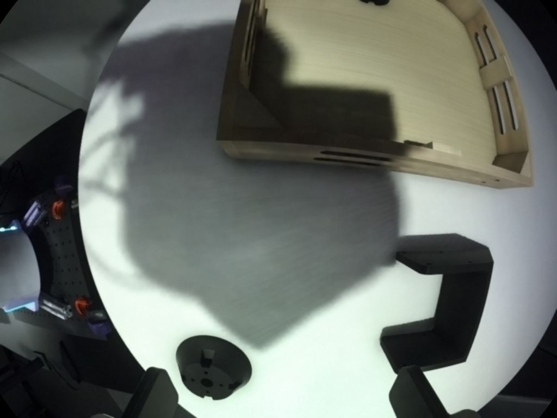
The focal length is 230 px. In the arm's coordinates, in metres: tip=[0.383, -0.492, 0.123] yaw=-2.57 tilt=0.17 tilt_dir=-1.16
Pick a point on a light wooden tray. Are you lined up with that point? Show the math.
Light wooden tray: pixel (416, 65)
Going straight down, the gripper lands at: (277, 288)
Error right in the image ≈ 0.142 m
Error up in the image ≈ 0.210 m
Image right, in the arm's axes = (cos(yaw), sin(yaw)) = (cos(-2.57), sin(-2.57)) = (-0.841, -0.541)
Image up, in the arm's axes = (-sin(yaw), cos(yaw)) = (0.541, -0.841)
Move = error right × image right + error up × image up = 0.142 × (-0.841, -0.541) + 0.210 × (0.541, -0.841) = (-0.006, -0.253) m
Goal = tip + move = (0.383, -0.492) + (-0.006, -0.253) = (0.377, -0.745) m
Distance to move = √((-0.006)² + (-0.253)²) = 0.253 m
Lined up (within 0.02 m)? 0.253 ≥ 0.02, so no
